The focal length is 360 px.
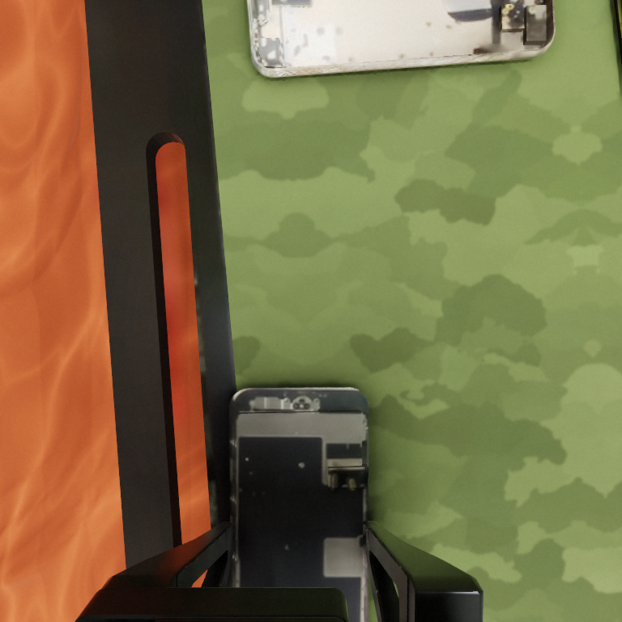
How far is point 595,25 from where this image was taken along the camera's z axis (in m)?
0.172

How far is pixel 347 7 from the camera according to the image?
16.9 centimetres

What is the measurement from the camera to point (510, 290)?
17.4 cm

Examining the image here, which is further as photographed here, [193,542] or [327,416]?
[327,416]

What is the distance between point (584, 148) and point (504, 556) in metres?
0.200

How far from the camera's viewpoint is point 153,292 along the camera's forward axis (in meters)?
0.176

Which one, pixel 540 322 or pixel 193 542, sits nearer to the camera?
pixel 193 542

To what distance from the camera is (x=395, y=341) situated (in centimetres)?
17.5

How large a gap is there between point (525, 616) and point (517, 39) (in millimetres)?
276

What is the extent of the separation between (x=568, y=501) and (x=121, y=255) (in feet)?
0.809

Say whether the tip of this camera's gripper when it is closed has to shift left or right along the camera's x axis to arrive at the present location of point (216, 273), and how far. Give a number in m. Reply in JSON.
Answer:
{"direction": "left", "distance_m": 0.040}

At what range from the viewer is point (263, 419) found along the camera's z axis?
16.6 cm

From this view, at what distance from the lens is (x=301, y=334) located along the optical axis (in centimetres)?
17.4

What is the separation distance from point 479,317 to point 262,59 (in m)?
0.157

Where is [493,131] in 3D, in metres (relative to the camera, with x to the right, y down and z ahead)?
(0.087, -0.085, 0.173)

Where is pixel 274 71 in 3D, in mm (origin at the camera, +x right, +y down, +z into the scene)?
(-16, -108, 164)

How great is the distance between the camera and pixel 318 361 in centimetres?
17.5

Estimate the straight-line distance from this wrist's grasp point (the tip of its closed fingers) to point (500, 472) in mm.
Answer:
101

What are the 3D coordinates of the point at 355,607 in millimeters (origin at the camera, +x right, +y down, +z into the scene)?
(21, 138, 169)

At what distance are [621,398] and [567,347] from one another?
0.036 m

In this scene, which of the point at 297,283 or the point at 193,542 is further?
the point at 297,283

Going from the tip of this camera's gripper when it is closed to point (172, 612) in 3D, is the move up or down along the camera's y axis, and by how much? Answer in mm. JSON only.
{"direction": "up", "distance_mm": 31}

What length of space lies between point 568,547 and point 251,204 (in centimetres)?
22.6

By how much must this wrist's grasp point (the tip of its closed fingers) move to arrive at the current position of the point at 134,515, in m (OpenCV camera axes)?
(-0.081, -0.005, 0.006)

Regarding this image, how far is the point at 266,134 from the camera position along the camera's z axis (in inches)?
6.79
